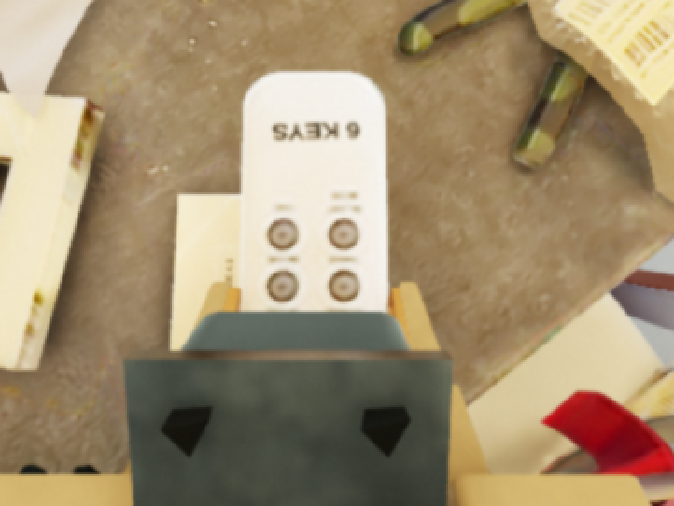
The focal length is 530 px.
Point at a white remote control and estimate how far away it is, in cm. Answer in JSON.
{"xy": [337, 251], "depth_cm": 13.3}
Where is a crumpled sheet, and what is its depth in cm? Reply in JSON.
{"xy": [27, 10], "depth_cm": 22.9}
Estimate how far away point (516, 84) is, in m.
0.240
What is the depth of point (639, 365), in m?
0.496
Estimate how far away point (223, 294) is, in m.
0.128
